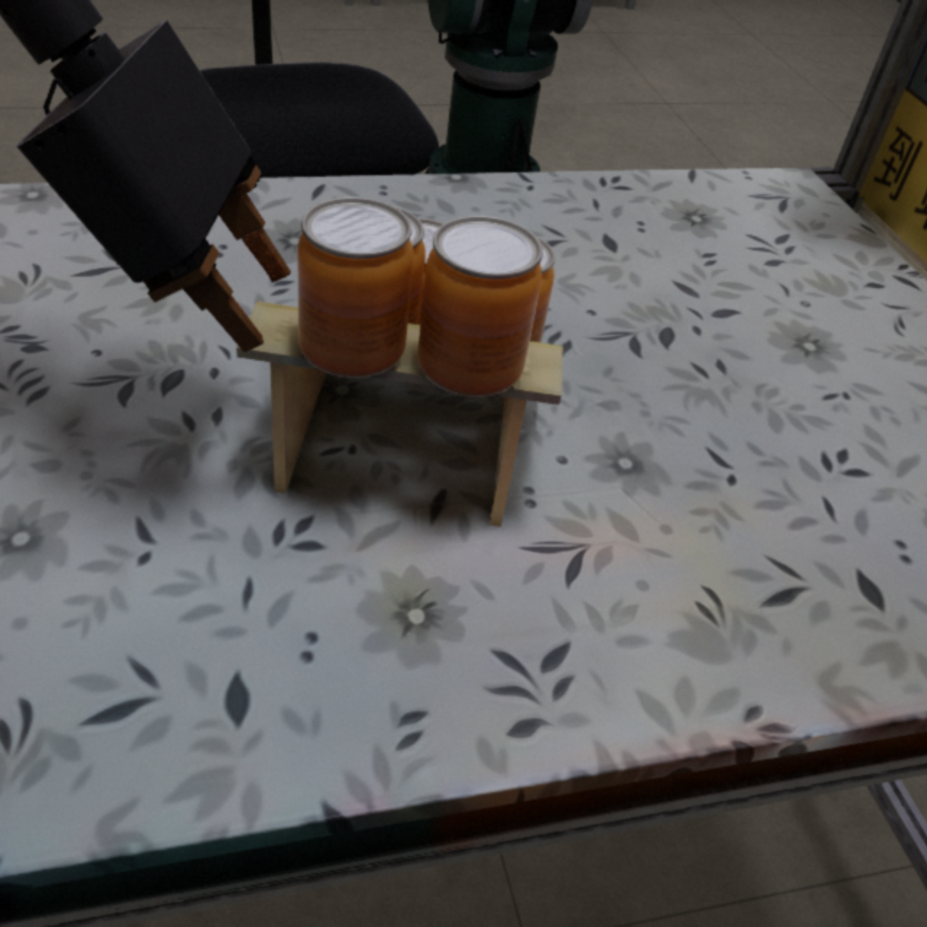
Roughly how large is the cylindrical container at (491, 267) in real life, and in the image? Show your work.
Physical size ≈ 10.3 cm
Edges: (460, 393), (494, 217)
Size in pixels = √((494 - 460)² + (393 - 217)²) = 179 px
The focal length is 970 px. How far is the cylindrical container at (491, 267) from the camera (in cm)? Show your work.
Depth = focal length × physical size / size in pixels = 970 × 10.3 / 179 = 55.8 cm
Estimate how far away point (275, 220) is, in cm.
94.2
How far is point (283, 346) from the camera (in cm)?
59.4
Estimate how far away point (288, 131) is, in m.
1.647
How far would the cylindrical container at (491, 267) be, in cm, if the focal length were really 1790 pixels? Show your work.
Depth = focal length × physical size / size in pixels = 1790 × 10.3 / 179 = 103.0 cm
